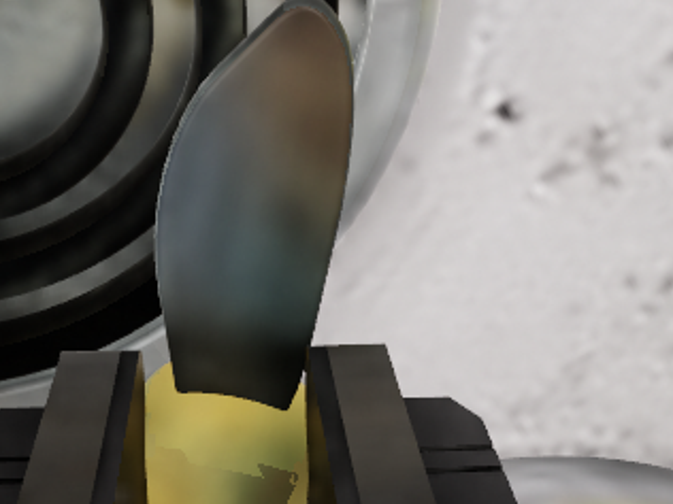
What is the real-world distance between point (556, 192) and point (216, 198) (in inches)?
4.41

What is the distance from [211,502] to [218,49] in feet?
0.25

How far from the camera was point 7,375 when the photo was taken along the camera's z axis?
0.752 feet

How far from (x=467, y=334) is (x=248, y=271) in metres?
0.11

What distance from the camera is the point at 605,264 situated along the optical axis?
0.26 metres

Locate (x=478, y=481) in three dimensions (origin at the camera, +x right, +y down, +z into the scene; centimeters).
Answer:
(1.0, 1.7, 13.5)

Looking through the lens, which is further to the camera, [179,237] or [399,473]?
[179,237]

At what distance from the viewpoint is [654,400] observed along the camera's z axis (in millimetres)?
266

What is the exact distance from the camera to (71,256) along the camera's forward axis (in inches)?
8.76

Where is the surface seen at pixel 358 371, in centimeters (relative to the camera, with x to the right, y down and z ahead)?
(0.2, 1.0, 14.6)

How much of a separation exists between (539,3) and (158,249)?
104 mm

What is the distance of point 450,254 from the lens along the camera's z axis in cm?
25.1

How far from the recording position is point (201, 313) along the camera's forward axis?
0.500 ft

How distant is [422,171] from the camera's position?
24.6 centimetres

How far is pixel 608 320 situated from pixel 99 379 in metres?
0.13

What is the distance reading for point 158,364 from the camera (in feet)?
0.78

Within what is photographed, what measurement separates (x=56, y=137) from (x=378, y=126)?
0.134 feet

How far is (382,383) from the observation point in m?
0.14

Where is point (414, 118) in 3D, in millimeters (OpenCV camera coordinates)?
(10, -18, 242)
